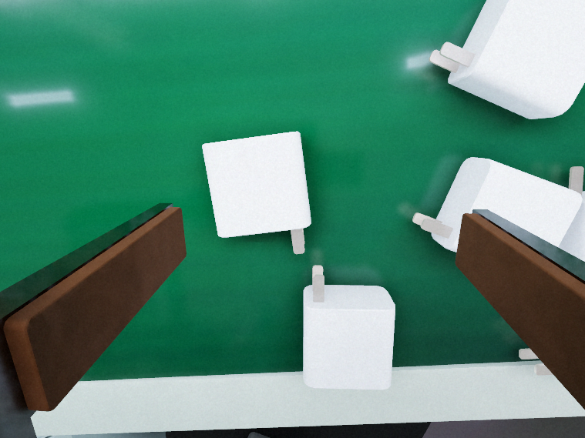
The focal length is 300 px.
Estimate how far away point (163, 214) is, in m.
0.076
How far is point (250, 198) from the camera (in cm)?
15.2
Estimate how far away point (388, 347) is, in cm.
16.4
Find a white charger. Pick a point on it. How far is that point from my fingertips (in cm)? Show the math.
Where the fingertips would meet: pixel (318, 238), depth ≈ 8.1 cm
White charger: pixel (250, 176), depth ≈ 15.0 cm
Ahead = object depth - fingertip depth = 15.0 - 8.1 = 6.9 cm
Right of the fingertips ≈ -2.8 cm
Down from the fingertips ≈ -1.9 cm
Straight-line distance = √(ahead² + right² + down²) = √(6.9² + (-2.8)² + (-1.9)²) = 7.7 cm
